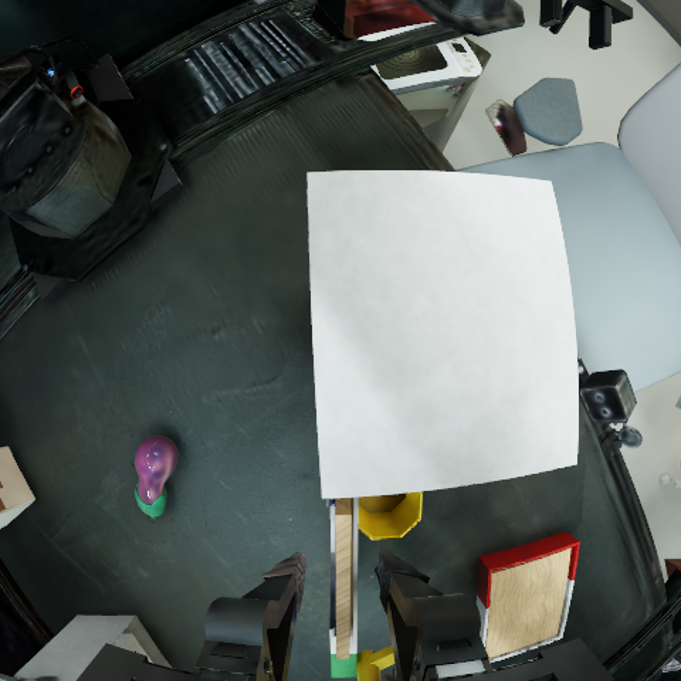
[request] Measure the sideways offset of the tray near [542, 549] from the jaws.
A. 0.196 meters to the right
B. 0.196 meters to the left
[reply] A. 0.196 meters to the right
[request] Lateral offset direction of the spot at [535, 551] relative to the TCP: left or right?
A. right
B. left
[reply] A. right
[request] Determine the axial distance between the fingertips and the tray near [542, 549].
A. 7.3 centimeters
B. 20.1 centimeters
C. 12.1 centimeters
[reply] C. 12.1 centimeters
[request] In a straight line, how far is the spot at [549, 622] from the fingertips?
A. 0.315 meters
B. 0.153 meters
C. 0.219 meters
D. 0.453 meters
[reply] A. 0.315 meters
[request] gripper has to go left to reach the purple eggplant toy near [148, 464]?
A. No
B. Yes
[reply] B. Yes
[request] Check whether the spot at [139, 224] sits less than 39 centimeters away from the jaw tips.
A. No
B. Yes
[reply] B. Yes
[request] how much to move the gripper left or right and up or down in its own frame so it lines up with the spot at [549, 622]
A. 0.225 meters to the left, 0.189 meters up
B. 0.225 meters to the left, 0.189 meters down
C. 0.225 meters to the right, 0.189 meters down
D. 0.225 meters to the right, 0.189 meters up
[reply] C. 0.225 meters to the right, 0.189 meters down
